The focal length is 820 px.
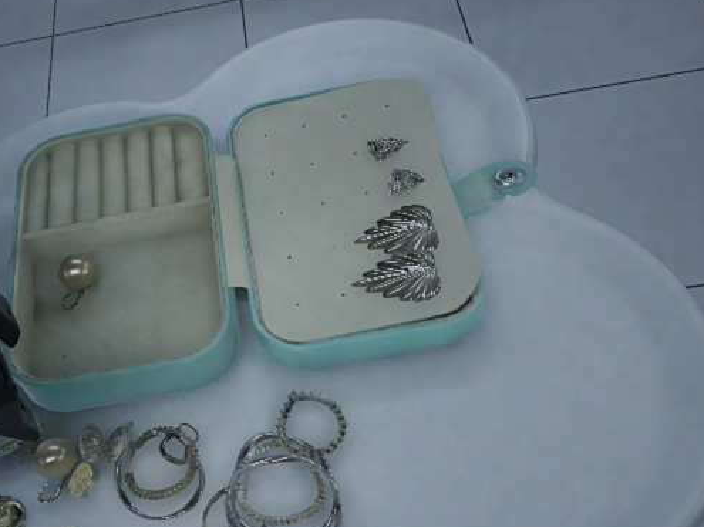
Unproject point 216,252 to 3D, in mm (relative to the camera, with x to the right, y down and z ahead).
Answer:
(-64, -6, 386)

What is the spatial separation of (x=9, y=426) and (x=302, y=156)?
211 mm

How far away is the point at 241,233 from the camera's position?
398mm

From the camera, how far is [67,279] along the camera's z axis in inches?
15.38

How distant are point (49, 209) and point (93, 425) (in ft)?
0.404

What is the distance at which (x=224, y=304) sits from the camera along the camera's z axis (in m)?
0.367

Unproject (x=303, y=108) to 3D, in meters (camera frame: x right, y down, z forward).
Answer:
(-0.027, -0.084, 0.448)

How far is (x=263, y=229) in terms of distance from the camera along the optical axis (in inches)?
15.81

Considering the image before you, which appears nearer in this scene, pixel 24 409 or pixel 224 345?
pixel 24 409

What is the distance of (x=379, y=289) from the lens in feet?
1.219

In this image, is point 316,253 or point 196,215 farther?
point 196,215

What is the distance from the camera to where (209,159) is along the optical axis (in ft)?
1.381

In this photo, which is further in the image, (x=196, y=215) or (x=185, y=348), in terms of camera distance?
(x=196, y=215)

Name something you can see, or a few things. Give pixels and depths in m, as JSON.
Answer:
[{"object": "open jewelry box", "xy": [124, 171], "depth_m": 0.429}, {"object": "silver fan earring", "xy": [401, 277], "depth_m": 0.372}, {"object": "pearl earring", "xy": [56, 453], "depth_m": 0.339}]

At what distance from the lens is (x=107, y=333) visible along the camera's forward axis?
0.388 m

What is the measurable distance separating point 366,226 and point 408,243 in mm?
24

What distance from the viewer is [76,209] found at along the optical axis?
0.415 meters

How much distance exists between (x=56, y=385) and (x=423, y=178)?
0.650ft
